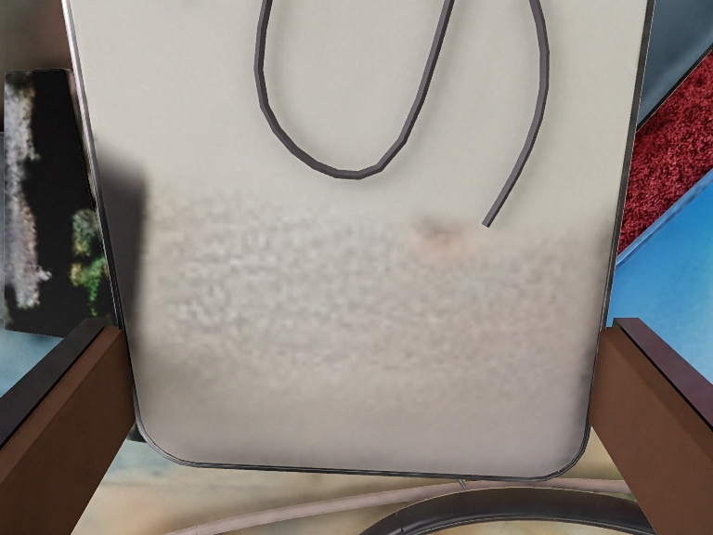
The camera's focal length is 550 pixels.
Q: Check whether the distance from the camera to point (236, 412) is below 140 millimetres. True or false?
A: True
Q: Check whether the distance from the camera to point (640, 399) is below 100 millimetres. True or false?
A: True
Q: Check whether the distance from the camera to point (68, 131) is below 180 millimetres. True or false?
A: True
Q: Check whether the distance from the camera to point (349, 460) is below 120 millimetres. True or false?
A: True
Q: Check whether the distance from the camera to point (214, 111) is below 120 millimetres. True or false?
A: True
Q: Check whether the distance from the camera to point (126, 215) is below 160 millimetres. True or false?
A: True
